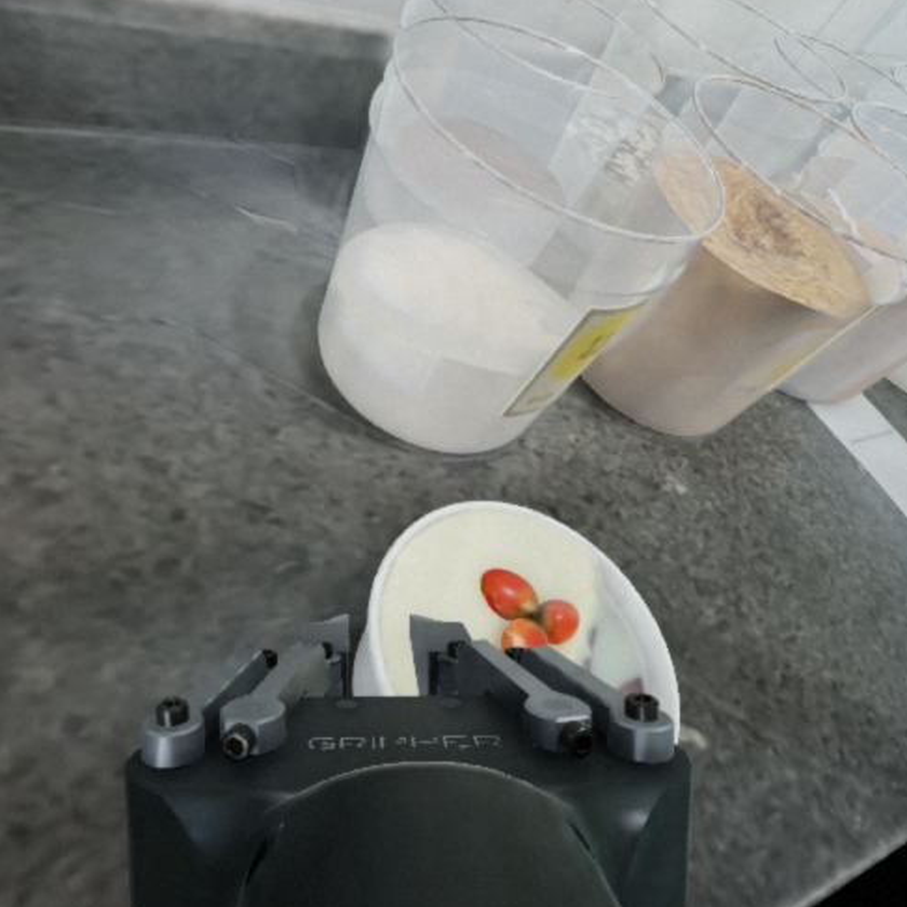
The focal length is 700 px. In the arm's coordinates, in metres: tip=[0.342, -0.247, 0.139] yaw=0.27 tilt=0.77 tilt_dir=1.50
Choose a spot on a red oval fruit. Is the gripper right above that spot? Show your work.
Red oval fruit: at (496, 589)
Where the gripper would land: (306, 706)
Offset right in the image ≈ 0.062 m
Offset up in the image ≈ 0.032 m
Image right, in the arm's axes = (cos(yaw), sin(yaw)) = (cos(0.27), sin(0.27)) = (0.964, 0.267)
Image up, in the arm's axes = (-sin(yaw), cos(yaw)) = (-0.267, 0.964)
Move = offset right × image right + offset up × image up = 0.062 × (0.964, 0.267) + 0.032 × (-0.267, 0.964) = (0.051, 0.047) m
Target = tip + move = (0.342, -0.247) + (0.051, 0.047) = (0.393, -0.200) m
Distance to move = √(0.051² + 0.047²) = 0.069 m
Lined up (within 0.02 m)? 0.069 ≥ 0.02, so no
